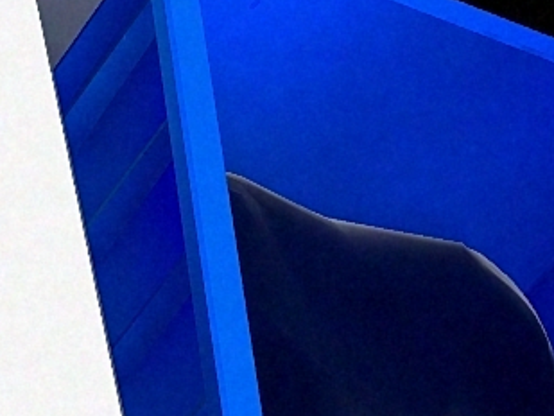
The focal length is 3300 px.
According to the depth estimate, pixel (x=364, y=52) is 1.68 m from the camera.
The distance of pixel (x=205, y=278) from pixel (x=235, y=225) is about 0.20 m.
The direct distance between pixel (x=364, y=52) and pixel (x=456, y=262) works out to 0.12 m.
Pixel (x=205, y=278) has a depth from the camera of 1.42 m.
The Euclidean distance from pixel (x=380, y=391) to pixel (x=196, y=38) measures 0.20 m.
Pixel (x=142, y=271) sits 1.53 m from the camera.
